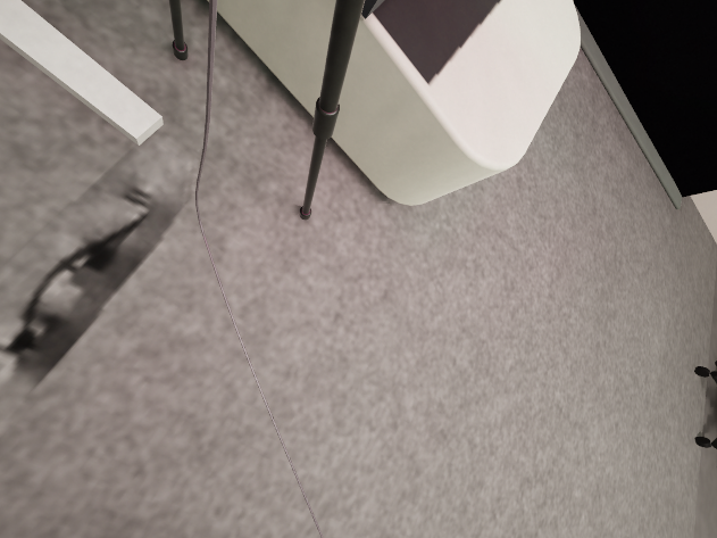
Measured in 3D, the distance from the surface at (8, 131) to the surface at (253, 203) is 37.6 centimeters.
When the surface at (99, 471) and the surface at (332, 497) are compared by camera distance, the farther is the surface at (332, 497).
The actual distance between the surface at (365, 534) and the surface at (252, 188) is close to 80.8 centimeters.
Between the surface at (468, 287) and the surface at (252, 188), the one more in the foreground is the surface at (252, 188).
